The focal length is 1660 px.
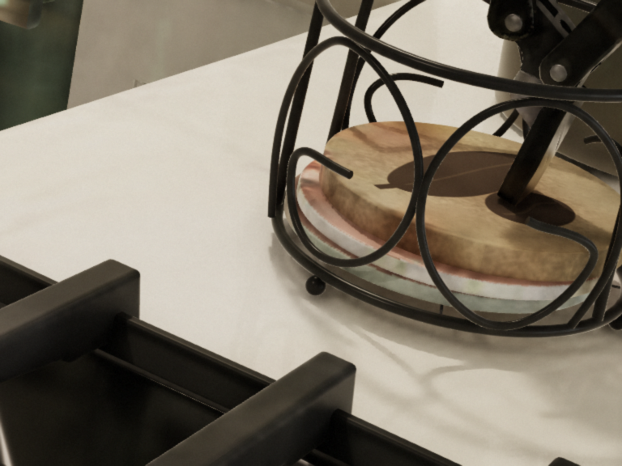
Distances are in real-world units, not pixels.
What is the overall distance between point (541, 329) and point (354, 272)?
2.19 inches

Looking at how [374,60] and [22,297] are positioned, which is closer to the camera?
[22,297]

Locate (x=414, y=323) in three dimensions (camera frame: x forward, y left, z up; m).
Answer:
(0.481, -0.030, -0.026)

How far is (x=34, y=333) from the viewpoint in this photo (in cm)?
36.8

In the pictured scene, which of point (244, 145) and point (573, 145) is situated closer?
point (244, 145)

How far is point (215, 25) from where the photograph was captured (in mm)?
1003

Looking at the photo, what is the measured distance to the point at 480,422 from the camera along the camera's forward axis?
0.434m

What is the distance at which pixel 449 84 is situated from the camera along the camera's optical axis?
0.701 m

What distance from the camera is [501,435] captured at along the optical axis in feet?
1.409

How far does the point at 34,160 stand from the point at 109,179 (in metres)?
0.025

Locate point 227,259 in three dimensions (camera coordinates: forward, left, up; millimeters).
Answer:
(495, 25, -8)

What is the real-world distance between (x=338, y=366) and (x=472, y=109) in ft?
1.039

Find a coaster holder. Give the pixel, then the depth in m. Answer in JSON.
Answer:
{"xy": [480, 326], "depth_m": 0.466}

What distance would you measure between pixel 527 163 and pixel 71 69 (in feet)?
2.094

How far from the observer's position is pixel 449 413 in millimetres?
435

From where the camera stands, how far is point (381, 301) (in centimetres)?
46.9

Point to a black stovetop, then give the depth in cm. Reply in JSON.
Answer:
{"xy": [110, 324], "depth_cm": 39.7}

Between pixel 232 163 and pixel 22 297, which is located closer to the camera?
pixel 22 297

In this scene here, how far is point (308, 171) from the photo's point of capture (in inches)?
20.44
